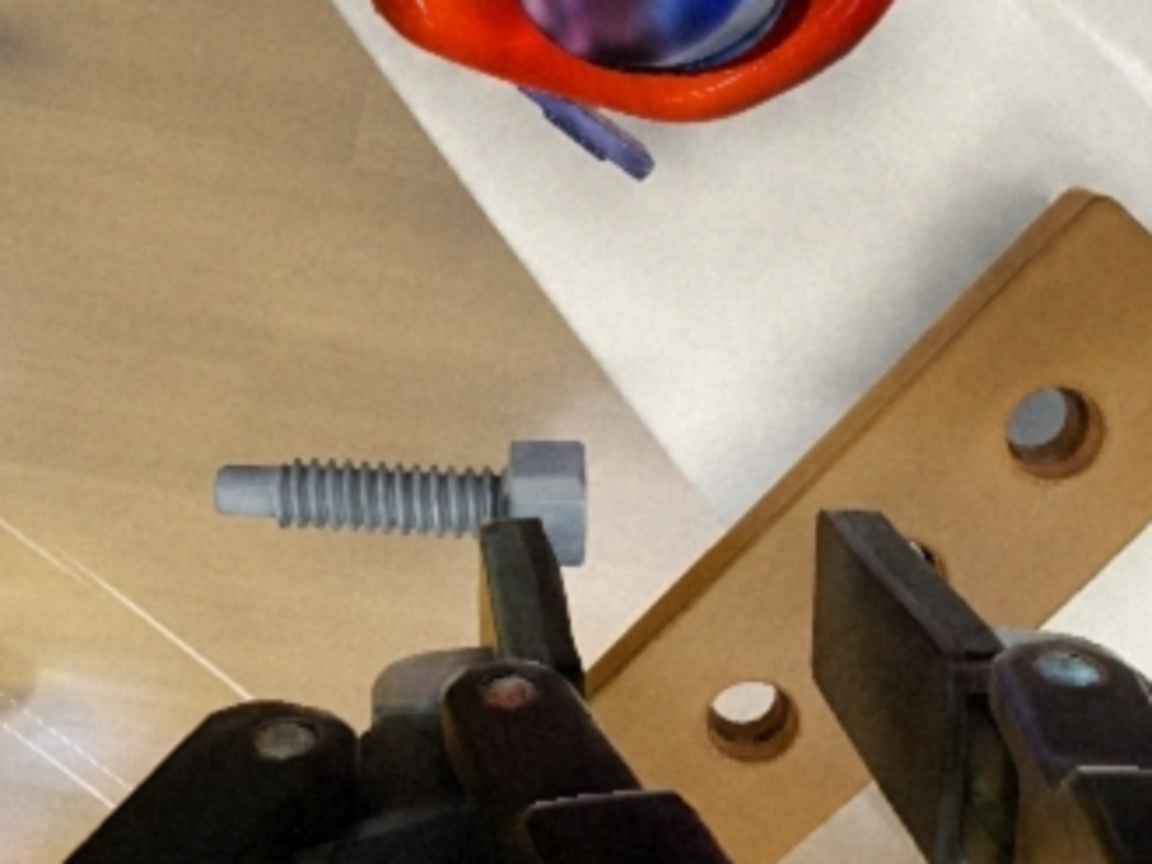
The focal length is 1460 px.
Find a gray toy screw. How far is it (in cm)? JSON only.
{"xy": [323, 491], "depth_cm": 20.6}
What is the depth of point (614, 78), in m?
0.174
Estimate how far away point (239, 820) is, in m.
0.103
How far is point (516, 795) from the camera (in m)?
0.105
